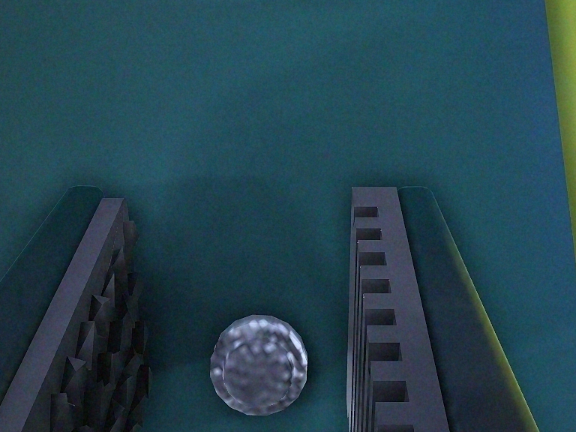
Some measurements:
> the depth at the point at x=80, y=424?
6.3 centimetres
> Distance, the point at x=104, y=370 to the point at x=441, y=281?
2.7 centimetres
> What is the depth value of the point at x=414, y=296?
6.1 centimetres
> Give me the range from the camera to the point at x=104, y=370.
6.7 centimetres
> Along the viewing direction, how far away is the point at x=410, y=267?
6.4 centimetres
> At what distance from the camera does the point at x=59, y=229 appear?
7.1 centimetres
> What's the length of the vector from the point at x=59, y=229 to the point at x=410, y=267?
2.9 centimetres
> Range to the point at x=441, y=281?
6.3 centimetres
